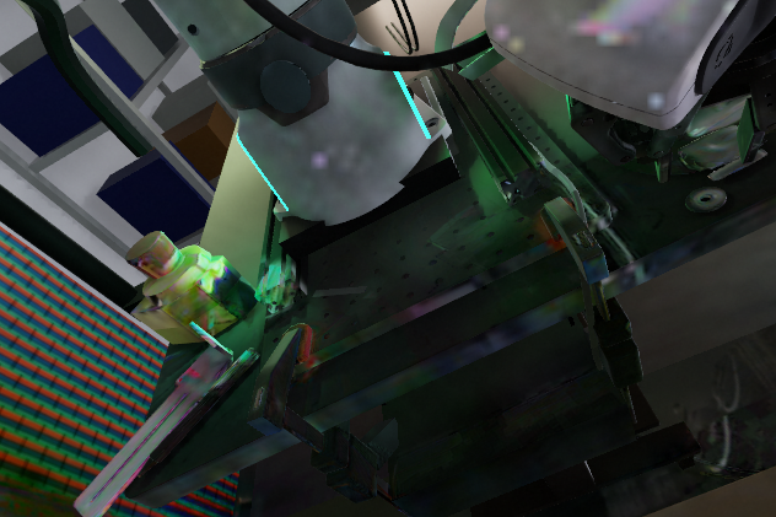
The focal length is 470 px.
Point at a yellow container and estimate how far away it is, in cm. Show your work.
Pixel: (225, 292)
Endpoints: (153, 331), (209, 253)
Size in pixels = √((209 - 153)² + (331 - 253)²) = 96 px
True size ≈ 10.1 cm
Distance = focal length · true size / size in pixels = 470 · 10.1 / 96 = 49.4 cm
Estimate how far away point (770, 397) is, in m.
1.081
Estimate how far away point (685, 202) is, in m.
0.323
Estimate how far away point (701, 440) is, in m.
1.083
